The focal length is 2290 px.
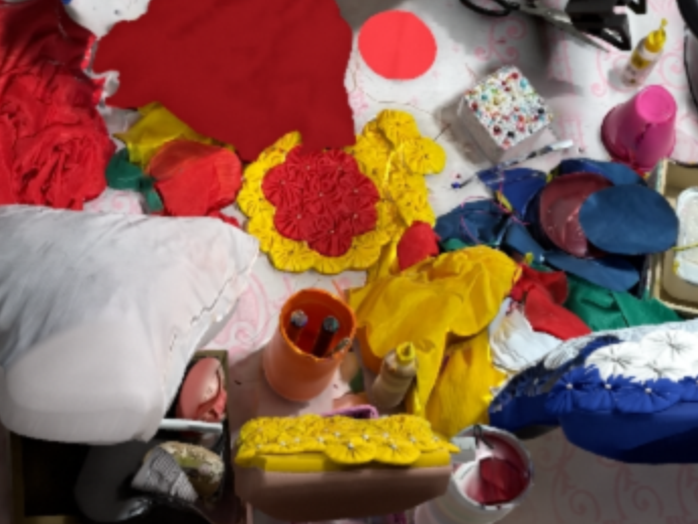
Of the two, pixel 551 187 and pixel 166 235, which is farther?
pixel 551 187

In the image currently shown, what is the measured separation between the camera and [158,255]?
2.444 m

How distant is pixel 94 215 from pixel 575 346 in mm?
540

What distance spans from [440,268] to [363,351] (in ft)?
0.433

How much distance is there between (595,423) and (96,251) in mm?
558

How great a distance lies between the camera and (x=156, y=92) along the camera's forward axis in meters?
2.775

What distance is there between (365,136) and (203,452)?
0.503 metres

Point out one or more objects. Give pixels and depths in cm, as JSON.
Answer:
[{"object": "white pillow", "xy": [51, 346], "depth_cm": 234.4}]

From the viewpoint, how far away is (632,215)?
2751 millimetres

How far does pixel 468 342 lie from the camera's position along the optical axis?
8.637 feet

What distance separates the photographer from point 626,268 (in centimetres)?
274.4

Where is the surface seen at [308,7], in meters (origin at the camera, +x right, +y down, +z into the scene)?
(-0.050, -0.318, 2.852)

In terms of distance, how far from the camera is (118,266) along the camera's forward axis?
241.2 cm

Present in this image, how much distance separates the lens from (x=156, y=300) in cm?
240.1

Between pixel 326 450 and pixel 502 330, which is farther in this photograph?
pixel 502 330

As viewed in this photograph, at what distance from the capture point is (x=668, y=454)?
2324 millimetres

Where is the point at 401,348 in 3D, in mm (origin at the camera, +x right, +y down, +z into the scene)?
(59, 97, 2562)

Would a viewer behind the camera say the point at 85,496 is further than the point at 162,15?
No
